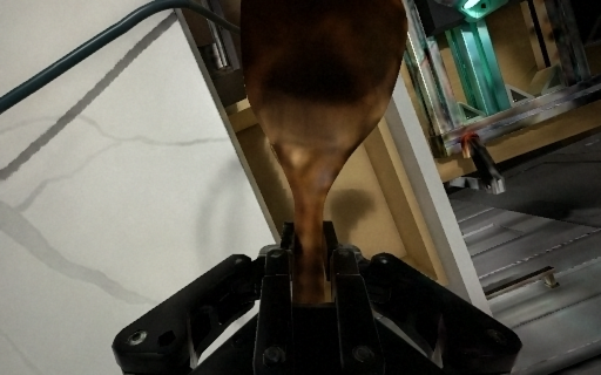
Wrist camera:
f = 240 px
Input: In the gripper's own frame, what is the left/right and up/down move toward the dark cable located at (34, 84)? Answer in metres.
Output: left: 0.214; up: 0.101
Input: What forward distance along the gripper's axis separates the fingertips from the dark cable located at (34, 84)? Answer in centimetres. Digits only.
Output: 5.5
